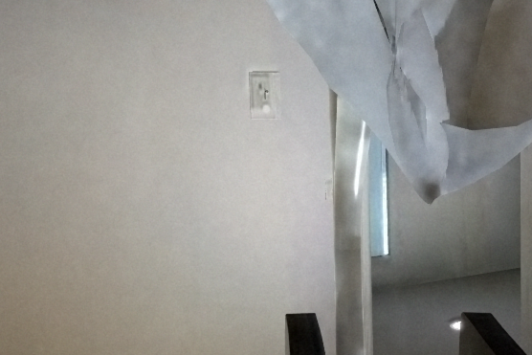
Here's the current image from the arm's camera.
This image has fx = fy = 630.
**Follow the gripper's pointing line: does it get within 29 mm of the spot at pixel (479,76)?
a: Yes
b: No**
b

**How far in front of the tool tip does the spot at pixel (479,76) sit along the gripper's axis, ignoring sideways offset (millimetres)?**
12 mm

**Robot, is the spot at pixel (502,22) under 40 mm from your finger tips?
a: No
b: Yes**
a

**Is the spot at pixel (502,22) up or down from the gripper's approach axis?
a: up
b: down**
a

